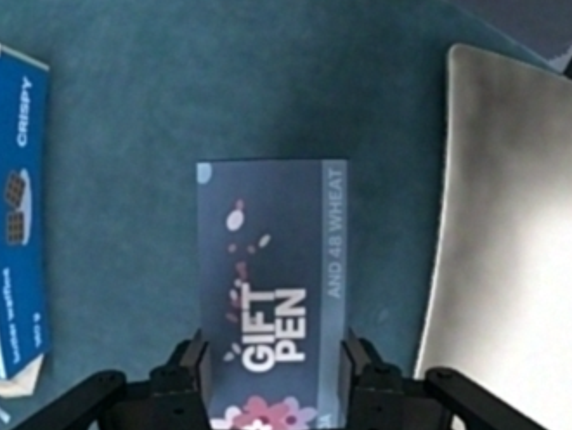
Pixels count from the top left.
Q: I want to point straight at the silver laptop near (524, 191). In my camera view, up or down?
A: up
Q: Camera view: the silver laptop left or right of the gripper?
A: right
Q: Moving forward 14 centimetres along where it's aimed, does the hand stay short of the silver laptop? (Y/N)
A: N
